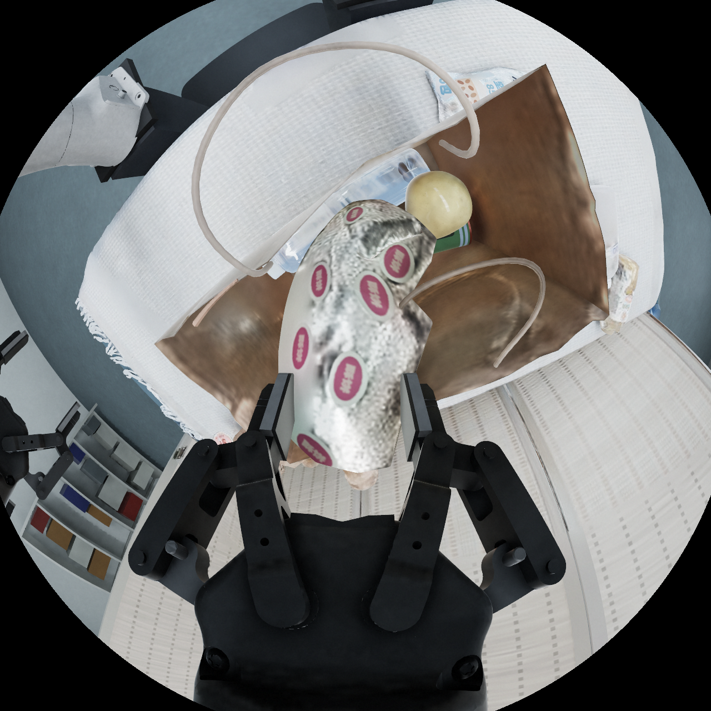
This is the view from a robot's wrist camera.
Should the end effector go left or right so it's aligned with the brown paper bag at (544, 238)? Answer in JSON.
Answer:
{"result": "right"}
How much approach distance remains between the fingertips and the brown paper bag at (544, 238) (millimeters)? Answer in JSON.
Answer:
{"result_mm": 83}
